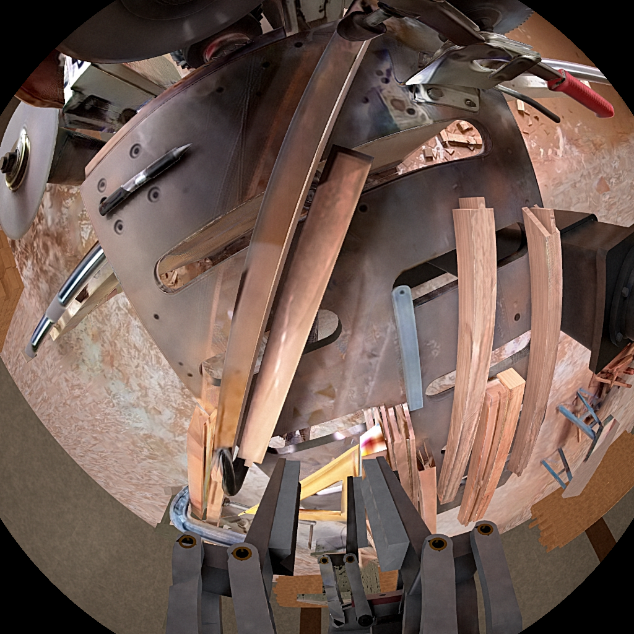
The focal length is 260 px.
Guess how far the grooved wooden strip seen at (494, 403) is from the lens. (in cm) Roughly 27.0cm.
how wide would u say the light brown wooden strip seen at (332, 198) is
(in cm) Roughly 3.6cm.
